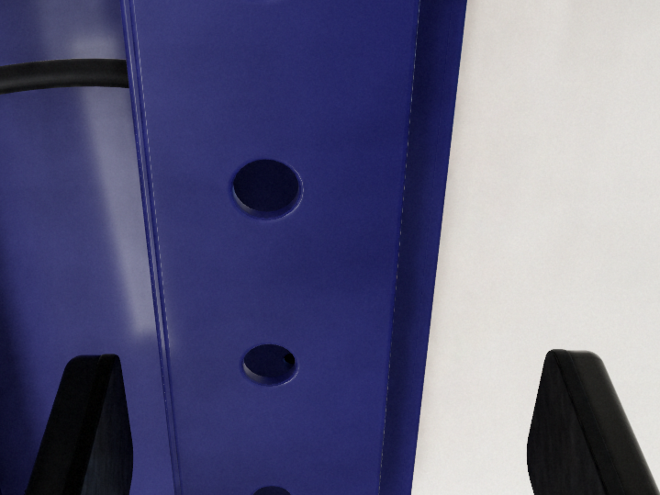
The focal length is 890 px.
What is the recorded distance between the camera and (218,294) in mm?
89

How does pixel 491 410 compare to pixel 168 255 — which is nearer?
pixel 168 255

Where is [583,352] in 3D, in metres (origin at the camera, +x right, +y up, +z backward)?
(0.032, -0.013, -0.113)

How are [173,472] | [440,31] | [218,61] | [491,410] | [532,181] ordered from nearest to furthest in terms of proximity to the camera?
1. [218,61]
2. [173,472]
3. [440,31]
4. [532,181]
5. [491,410]

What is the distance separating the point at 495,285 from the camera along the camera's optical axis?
0.191 metres

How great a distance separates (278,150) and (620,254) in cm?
12.6

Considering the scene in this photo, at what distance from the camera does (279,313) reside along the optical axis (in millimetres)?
91

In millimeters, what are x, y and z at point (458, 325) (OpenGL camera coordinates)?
(28, -17, -196)

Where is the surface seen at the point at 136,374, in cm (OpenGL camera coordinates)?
(-3.5, -2.3, -15.9)

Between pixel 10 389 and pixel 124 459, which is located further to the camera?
pixel 10 389

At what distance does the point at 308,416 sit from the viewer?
0.099m

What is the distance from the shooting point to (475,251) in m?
0.186

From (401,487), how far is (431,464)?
44 millimetres

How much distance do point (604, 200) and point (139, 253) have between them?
9.4 centimetres

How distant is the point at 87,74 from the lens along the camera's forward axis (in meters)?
0.079

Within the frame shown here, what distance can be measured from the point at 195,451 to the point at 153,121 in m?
0.041

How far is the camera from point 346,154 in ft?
0.268

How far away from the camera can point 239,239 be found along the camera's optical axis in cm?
8.6

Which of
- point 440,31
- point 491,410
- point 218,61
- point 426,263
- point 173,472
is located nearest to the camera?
point 218,61

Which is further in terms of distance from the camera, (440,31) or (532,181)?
(532,181)

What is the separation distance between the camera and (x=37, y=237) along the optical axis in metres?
0.142

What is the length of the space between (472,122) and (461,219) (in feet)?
0.070

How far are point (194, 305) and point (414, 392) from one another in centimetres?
8.3
